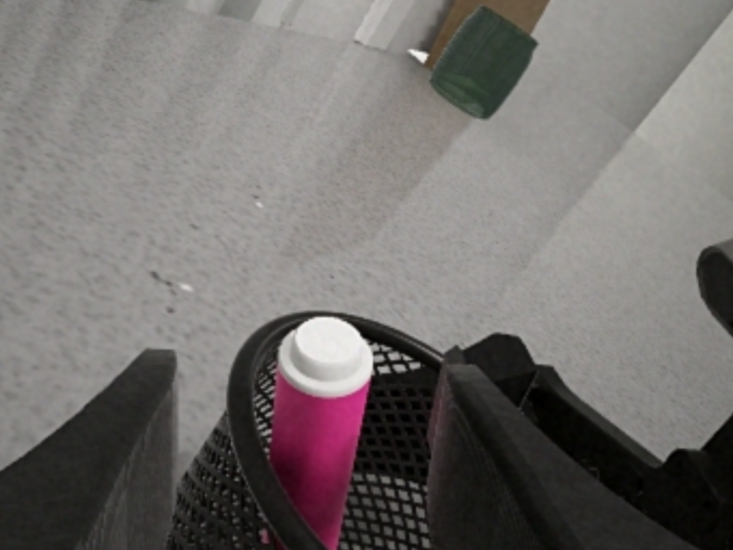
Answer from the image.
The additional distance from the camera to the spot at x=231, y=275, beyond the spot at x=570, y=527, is 12 inches.
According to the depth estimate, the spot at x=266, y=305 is 15 inches from the camera.
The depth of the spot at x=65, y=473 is 3 inches.
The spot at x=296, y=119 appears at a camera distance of 25 inches.
